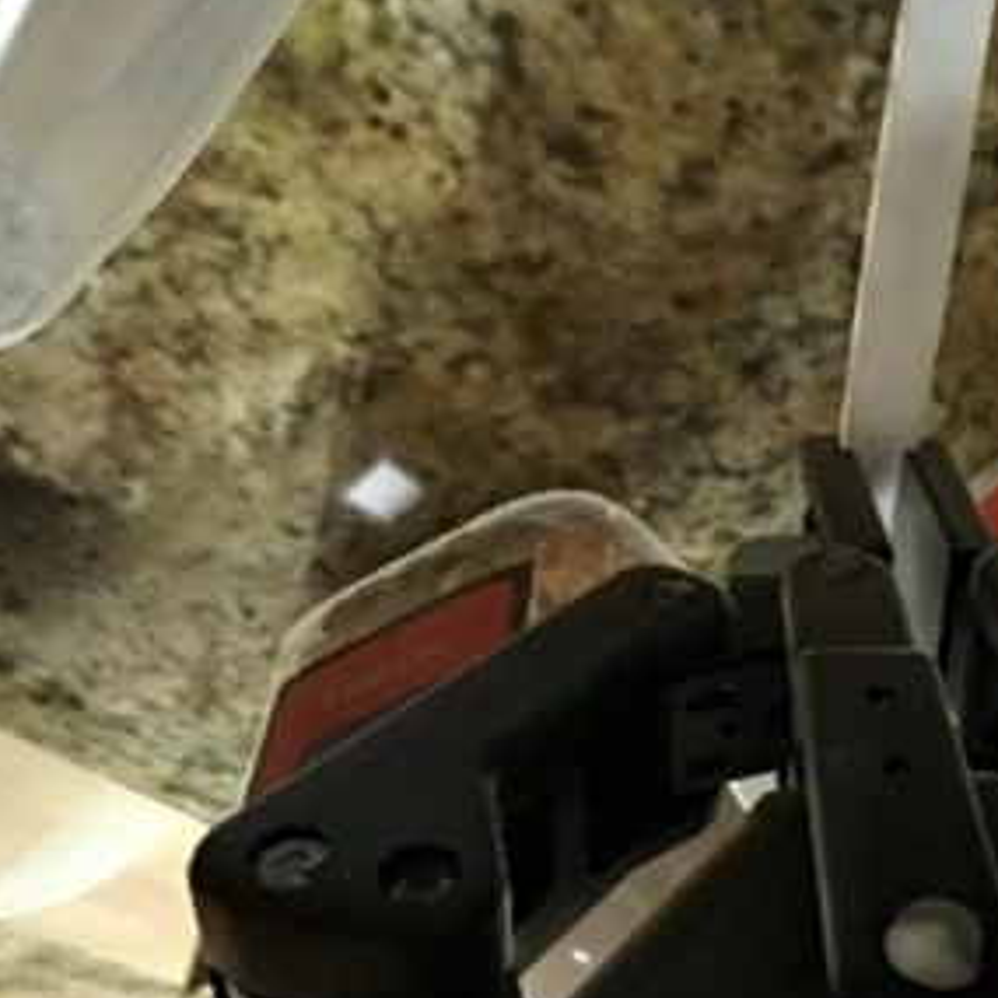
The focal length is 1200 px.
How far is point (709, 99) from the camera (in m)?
0.258
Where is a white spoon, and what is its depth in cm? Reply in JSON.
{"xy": [901, 285], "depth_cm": 14.6}
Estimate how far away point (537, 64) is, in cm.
25.3
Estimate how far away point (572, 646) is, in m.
0.113
